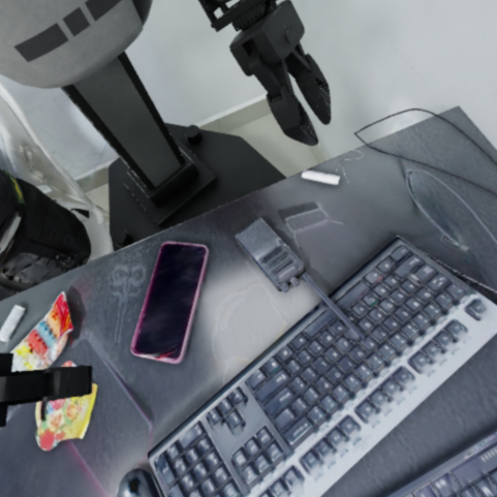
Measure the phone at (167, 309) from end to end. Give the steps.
Physical size ≈ 17.7 cm
Edge pixels: (155, 359), (184, 243)
Size in the image = √((184 − 155)² + (359 − 243)²) = 120 px
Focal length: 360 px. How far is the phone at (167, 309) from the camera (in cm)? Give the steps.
Depth = focal length × physical size / size in the image = 360 × 17.7 / 120 = 53.1 cm
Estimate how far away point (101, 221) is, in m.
1.069
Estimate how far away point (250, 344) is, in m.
0.517
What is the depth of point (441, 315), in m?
0.454
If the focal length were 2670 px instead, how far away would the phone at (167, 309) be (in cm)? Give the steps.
Depth = focal length × physical size / size in the image = 2670 × 17.7 / 120 = 393.8 cm
